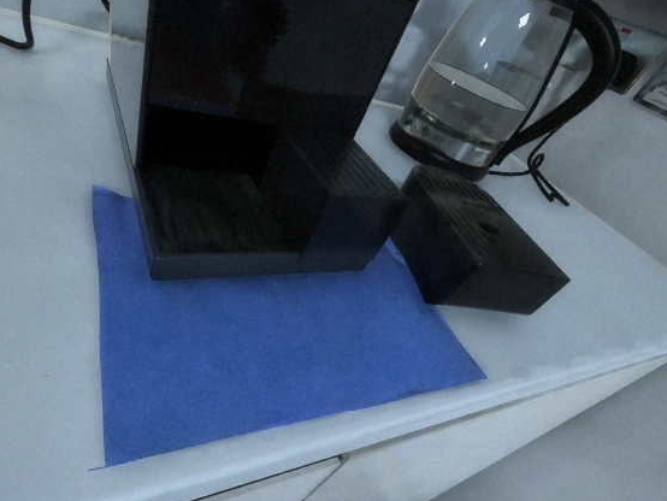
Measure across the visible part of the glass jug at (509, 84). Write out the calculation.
Physical size ≈ 20.0 cm
Endpoints: (443, 37), (564, 123)
Apparent size = √((564 − 443)² + (123 − 37)²) = 148 px
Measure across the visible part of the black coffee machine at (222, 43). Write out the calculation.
Physical size ≈ 23.8 cm
Endpoints: (108, 40), (395, 50)
Apparent size = √((395 − 108)² + (50 − 40)²) = 287 px
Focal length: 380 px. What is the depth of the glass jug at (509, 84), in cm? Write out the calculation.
Distance from the camera = focal length × physical size ÷ apparent size = 380 × 20.0 ÷ 148 = 51.4 cm
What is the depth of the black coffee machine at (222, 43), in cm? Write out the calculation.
Distance from the camera = focal length × physical size ÷ apparent size = 380 × 23.8 ÷ 287 = 31.5 cm
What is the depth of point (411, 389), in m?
0.24
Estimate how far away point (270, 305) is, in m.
0.26
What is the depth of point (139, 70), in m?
0.24
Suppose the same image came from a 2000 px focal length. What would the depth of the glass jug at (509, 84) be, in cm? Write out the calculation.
Distance from the camera = focal length × physical size ÷ apparent size = 2000 × 20.0 ÷ 148 = 270.3 cm
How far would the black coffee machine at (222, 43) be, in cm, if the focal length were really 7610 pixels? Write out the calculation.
Distance from the camera = focal length × physical size ÷ apparent size = 7610 × 23.8 ÷ 287 = 631.1 cm
